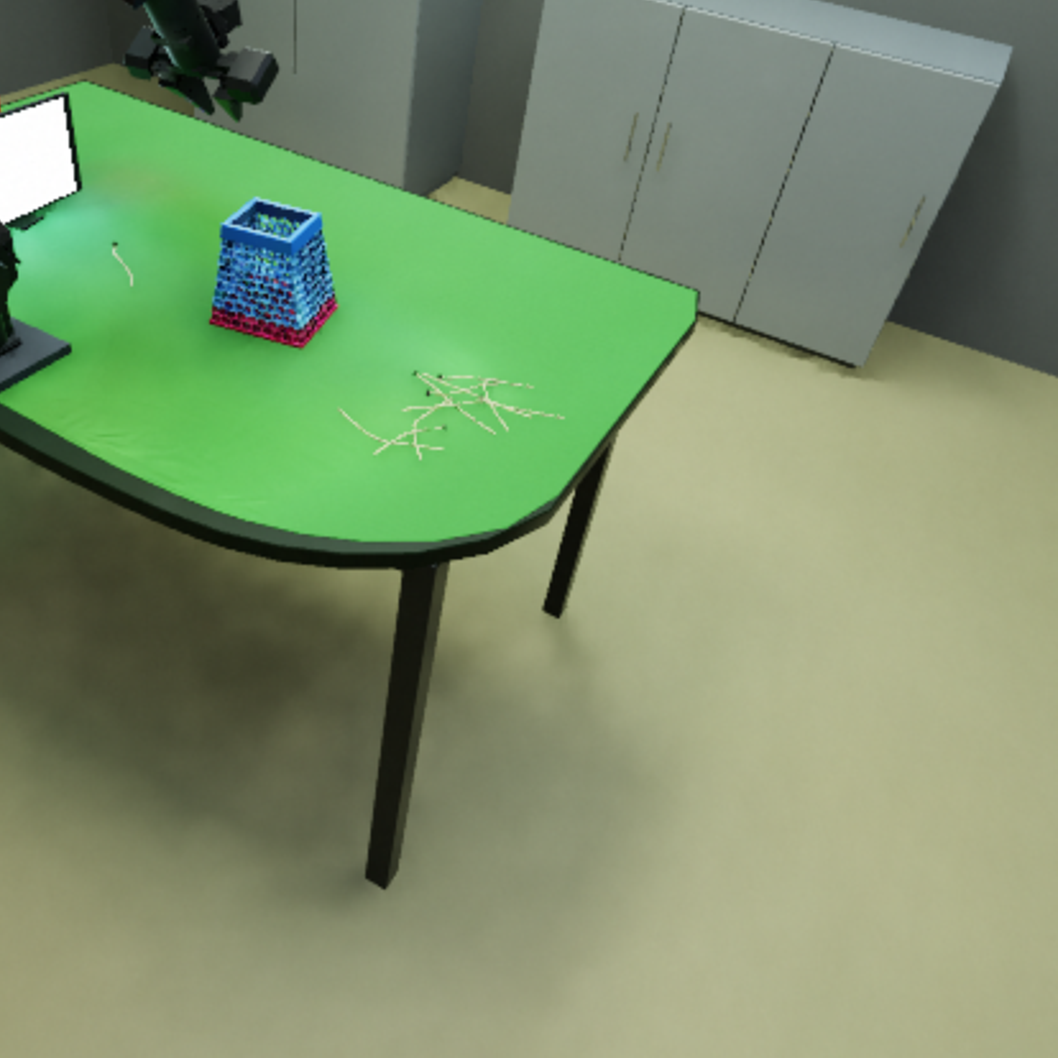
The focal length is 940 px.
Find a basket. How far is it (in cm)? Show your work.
Position in the image: (249, 315)
Endpoints: (261, 337), (293, 207)
Size in pixels = √((293 − 261)² + (337 − 207)²) = 134 px
True size ≈ 17.1 cm
Distance = focal length × true size ÷ size in pixels = 940 × 17.1 ÷ 134 = 120.0 cm
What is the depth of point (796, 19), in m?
2.513
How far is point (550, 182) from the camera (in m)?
2.941
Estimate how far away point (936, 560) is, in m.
2.229
